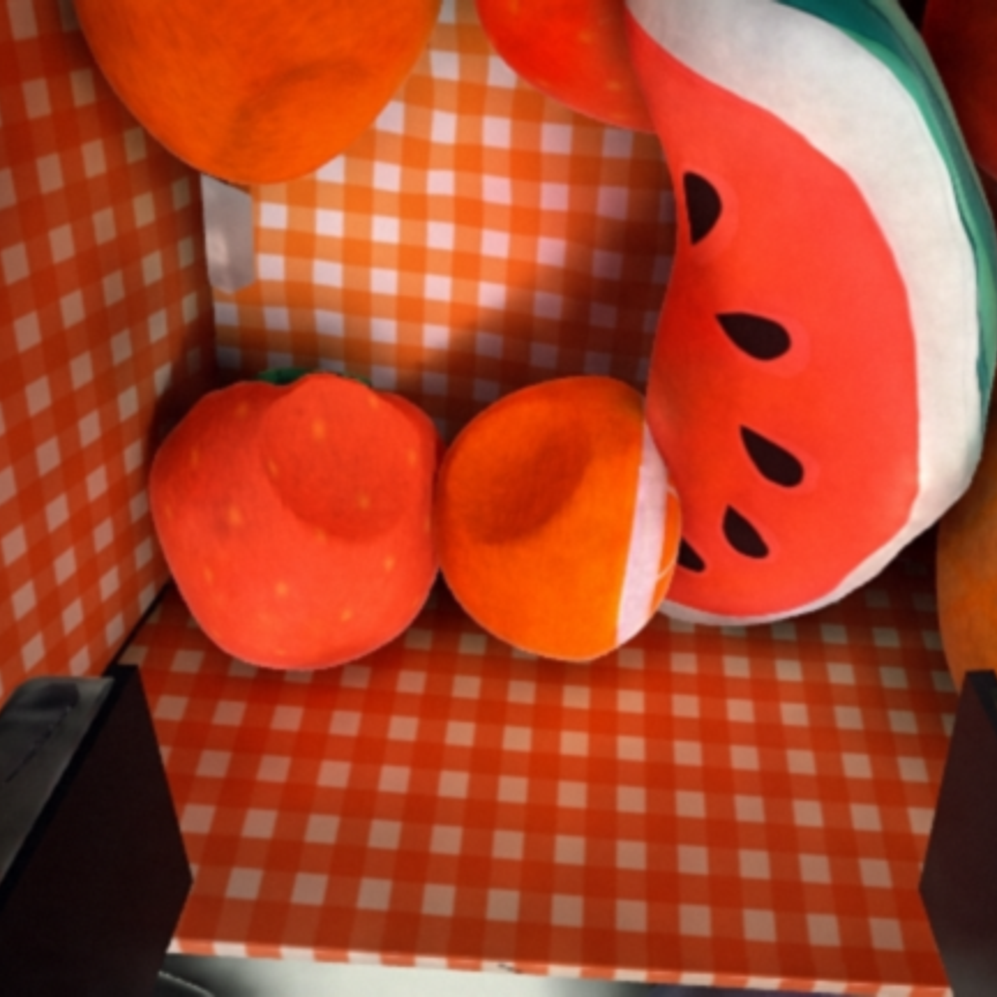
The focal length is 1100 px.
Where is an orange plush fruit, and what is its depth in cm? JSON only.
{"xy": [529, 497], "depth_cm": 18.9}
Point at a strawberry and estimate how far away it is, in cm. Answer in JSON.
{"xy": [301, 555], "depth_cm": 18.4}
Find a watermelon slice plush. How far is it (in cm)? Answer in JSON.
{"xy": [882, 275], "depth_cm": 14.8}
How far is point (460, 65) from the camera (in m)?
0.193
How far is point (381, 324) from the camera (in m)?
0.217
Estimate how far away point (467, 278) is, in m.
0.212
